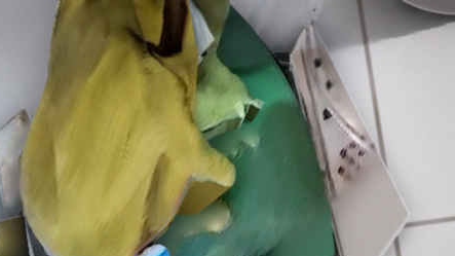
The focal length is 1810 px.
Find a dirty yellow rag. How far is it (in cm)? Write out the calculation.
Location: (88, 145)
Edge pixels: (19, 155), (192, 111)
Apparent size = √((192 − 19)² + (155 − 111)²) = 179 px
True size ≈ 11.5 cm
Depth = focal length × true size / apparent size = 1810 × 11.5 / 179 = 116.3 cm
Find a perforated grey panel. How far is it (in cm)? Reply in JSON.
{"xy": [348, 163], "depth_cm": 120.2}
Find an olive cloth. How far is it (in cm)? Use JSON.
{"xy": [219, 9], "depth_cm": 119.6}
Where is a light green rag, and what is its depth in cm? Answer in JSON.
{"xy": [227, 107], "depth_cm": 117.8}
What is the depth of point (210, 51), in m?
1.185
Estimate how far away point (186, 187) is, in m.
1.167
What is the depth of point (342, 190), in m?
1.199
